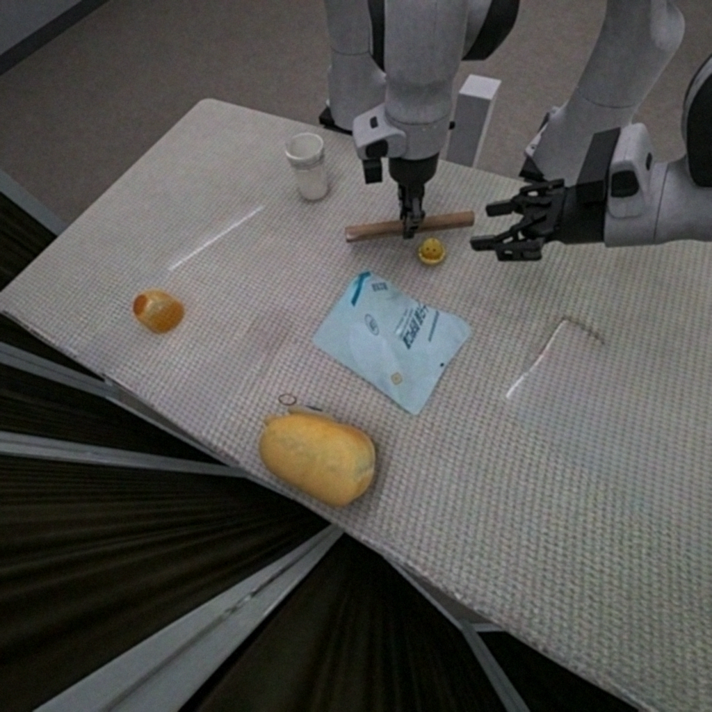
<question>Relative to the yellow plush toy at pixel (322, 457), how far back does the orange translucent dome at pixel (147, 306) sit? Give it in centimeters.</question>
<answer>Along the optical axis, the orange translucent dome at pixel (147, 306) is offset behind the yellow plush toy at pixel (322, 457) by 16.9 cm.</answer>
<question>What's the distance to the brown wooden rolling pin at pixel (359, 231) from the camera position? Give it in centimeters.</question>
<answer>Along the camera's viewing axis, the brown wooden rolling pin at pixel (359, 231) is 59.8 cm out.</answer>
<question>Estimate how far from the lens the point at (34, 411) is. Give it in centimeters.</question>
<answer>The camera depth at the point at (34, 411) is 62.2 cm.</answer>
